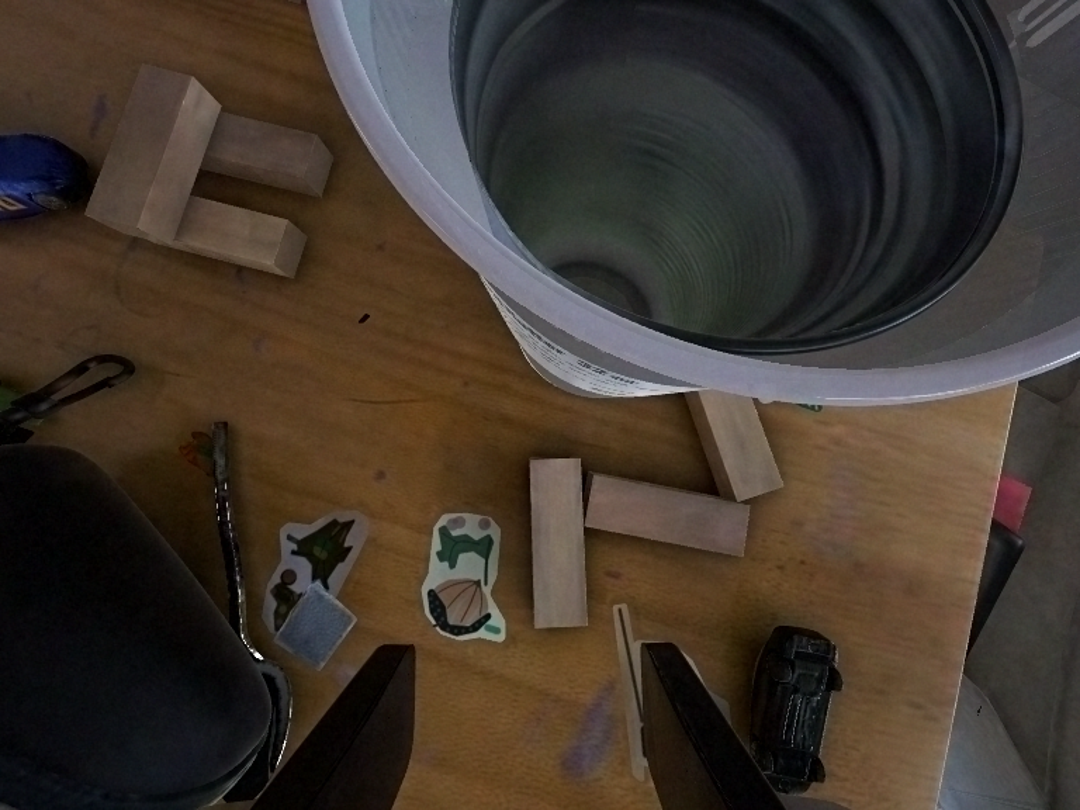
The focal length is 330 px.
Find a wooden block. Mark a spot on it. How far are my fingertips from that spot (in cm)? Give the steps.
Where the fingertips would meet: pixel (528, 682), depth ≈ 6.8 cm
Wooden block: pixel (166, 149), depth ≈ 14.9 cm
Ahead = object depth − fingertip depth = 14.9 − 6.8 = 8.1 cm
Right of the fingertips ≈ -16.6 cm
Down from the fingertips ≈ -17.2 cm
Straight-line distance = √(ahead² + right² + down²) = √(8.1² + (-16.6)² + (-17.2)²) = 25.2 cm
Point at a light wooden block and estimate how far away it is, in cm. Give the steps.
Position in the image: (550, 589)
Edge pixels: (554, 455), (561, 627)
Apparent size = √((561 − 554)² + (627 − 455)²) = 172 px
True size ≈ 7.7 cm
Distance = focal length × true size / apparent size = 330 × 7.7 / 172 = 14.8 cm
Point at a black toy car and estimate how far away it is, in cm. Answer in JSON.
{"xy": [781, 713], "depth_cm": 14.5}
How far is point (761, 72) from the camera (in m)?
0.081
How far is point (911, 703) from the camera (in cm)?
16.5
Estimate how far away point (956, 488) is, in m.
0.174
